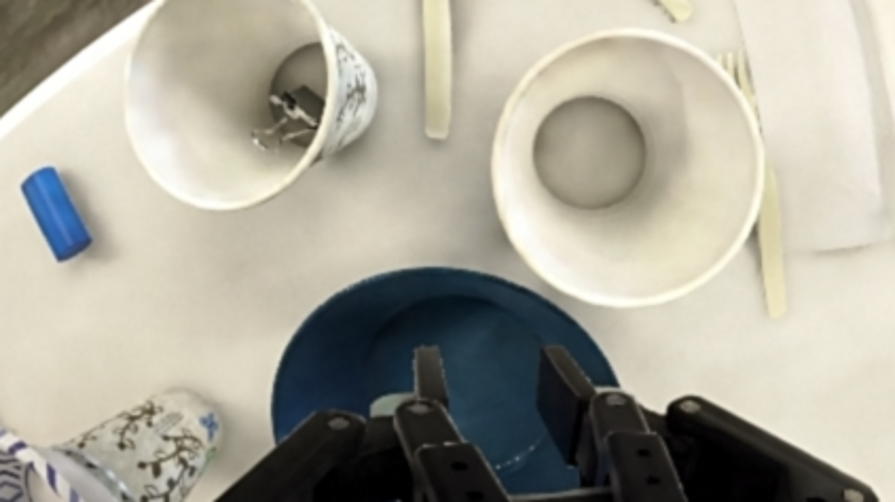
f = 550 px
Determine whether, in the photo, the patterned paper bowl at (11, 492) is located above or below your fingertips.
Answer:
below
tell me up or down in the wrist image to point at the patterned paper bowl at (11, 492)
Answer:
down
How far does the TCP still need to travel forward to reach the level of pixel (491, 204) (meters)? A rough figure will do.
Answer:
0.13
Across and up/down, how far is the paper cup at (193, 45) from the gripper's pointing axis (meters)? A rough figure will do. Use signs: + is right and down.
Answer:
[-0.11, -0.11]
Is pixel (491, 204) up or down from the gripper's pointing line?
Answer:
up
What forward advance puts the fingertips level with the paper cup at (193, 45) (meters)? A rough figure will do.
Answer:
0.07
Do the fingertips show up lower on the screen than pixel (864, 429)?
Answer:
no
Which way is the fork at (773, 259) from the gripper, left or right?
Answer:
right
